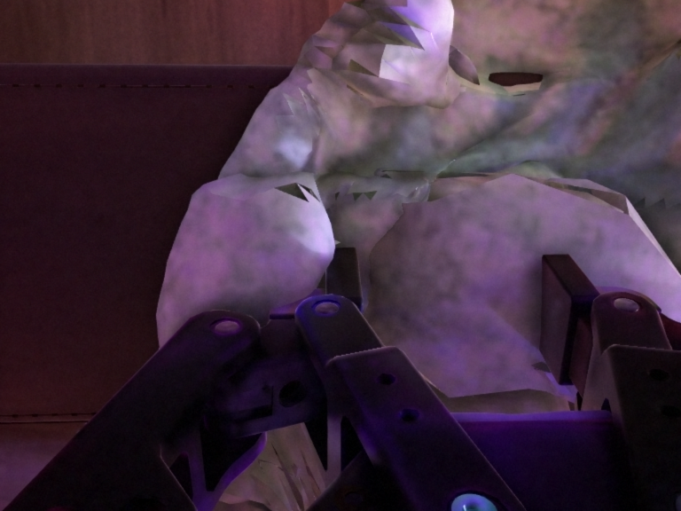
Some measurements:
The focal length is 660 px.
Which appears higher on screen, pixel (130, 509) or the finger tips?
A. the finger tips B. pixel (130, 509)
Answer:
A
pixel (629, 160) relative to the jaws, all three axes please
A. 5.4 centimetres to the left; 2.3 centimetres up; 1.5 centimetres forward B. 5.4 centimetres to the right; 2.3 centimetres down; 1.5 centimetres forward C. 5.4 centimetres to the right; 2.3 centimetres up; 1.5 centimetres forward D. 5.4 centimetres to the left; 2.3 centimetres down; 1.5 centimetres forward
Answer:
C
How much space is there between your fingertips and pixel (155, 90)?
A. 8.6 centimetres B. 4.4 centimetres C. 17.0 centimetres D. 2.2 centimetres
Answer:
A
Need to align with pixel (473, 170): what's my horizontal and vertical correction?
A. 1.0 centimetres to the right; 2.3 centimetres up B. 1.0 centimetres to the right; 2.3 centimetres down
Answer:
A
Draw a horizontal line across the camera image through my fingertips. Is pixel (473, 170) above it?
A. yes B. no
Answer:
A
